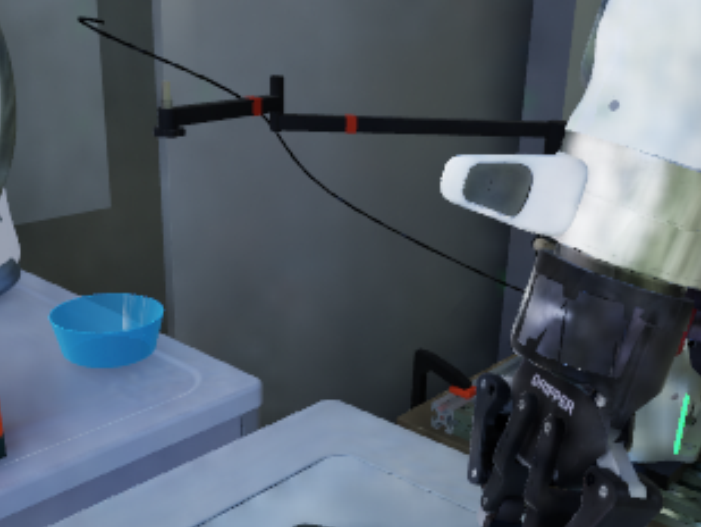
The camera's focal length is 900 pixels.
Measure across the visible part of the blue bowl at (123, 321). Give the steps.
Physical span ≈ 10.4 cm
Opposite edges: (55, 330), (158, 330)
Span in pixels = 158 - 55 = 103 px
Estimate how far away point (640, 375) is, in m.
0.39
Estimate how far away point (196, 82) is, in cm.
182.6
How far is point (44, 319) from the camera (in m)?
1.08
